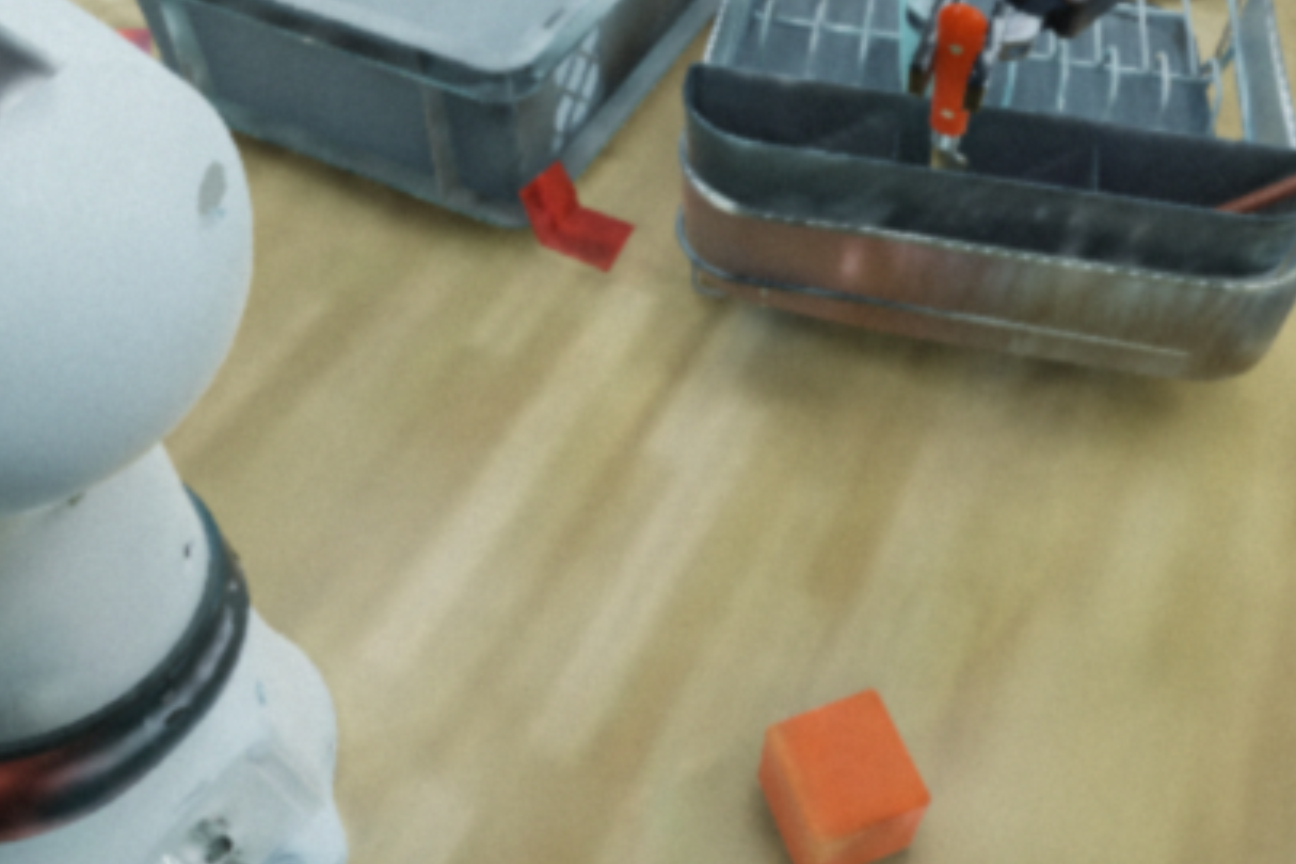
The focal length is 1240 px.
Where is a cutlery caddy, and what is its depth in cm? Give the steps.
Position in the image: (1076, 161)
Endpoints: (990, 245), (1010, 106)
Apparent size = sqrt((1010 - 990)^2 + (245 - 106)^2) = 140 px
Real size: about 6.8 cm
Depth = focal length * real size / apparent size = 1240 * 6.8 / 140 = 60.2 cm
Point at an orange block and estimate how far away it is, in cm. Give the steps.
Position in the image: (814, 760)
Endpoints: (812, 711), (874, 860)
Apparent size = sqrt((874 - 812)^2 + (860 - 711)^2) = 161 px
Real size: about 6.8 cm
Depth = focal length * real size / apparent size = 1240 * 6.8 / 161 = 52.4 cm
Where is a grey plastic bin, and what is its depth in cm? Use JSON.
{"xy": [478, 40], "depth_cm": 85.4}
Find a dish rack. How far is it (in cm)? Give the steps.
Position in the image: (1115, 328)
Endpoints: (675, 218), (1295, 306)
Apparent size = sqrt((1295 - 675)^2 + (306 - 218)^2) = 626 px
Real size: about 30.1 cm
Depth = focal length * real size / apparent size = 1240 * 30.1 / 626 = 59.6 cm
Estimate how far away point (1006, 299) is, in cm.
59.8
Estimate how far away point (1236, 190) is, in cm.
60.4
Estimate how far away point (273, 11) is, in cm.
69.6
